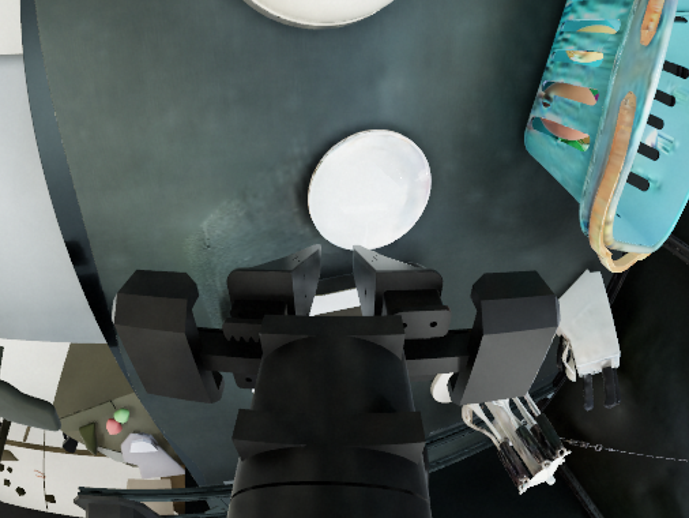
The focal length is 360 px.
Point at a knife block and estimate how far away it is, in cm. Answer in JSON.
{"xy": [584, 319], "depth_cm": 40.8}
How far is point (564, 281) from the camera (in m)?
0.445
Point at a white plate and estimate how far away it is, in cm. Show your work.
Location: (394, 172)
Edges: (324, 235), (415, 144)
Span in the image = sqrt((415 - 324)**2 + (235 - 144)**2) = 129 px
Physical span ~ 9.6 cm
Depth = focal length * physical span / span in the image = 360 * 9.6 / 129 = 26.8 cm
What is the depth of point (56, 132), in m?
0.181
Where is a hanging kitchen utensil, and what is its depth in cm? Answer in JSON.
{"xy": [514, 461], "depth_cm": 32.3}
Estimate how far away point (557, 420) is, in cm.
65.2
